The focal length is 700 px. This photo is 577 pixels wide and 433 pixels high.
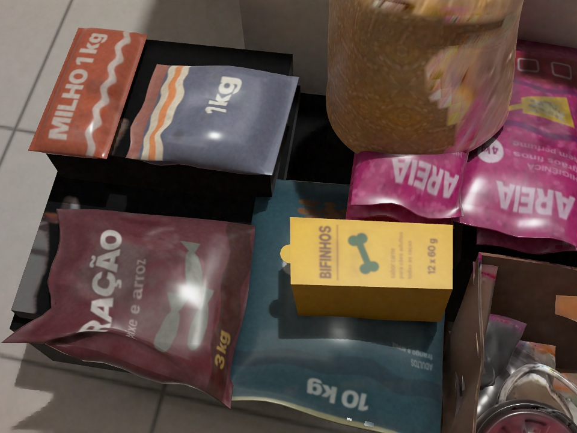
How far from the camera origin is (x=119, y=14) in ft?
5.191

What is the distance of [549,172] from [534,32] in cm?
25.0

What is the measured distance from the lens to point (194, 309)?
3.152 ft

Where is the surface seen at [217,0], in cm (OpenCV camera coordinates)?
(-16.2, -49.3, 159.2)

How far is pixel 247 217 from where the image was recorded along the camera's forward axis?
3.576ft

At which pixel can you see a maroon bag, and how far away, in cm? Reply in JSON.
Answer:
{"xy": [140, 288], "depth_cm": 96.6}

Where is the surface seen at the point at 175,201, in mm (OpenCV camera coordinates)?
(-179, -23, 1105)

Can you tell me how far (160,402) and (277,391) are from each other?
12.90 inches

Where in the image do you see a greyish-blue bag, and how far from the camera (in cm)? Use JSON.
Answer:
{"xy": [177, 104], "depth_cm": 98.2}

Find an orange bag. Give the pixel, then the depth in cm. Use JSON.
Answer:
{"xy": [74, 114], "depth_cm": 100.7}

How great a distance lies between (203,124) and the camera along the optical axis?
3.173 ft

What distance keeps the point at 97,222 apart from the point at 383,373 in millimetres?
470

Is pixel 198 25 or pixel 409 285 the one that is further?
pixel 198 25

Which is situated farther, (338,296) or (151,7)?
(151,7)

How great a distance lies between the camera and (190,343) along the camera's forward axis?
3.101ft

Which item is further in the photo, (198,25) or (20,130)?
(198,25)

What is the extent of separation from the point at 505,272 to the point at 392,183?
218 millimetres

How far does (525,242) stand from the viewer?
38.15 inches

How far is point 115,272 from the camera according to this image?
985 mm

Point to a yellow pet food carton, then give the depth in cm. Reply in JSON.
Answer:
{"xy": [333, 284], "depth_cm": 85.9}

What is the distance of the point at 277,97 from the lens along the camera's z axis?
1026mm
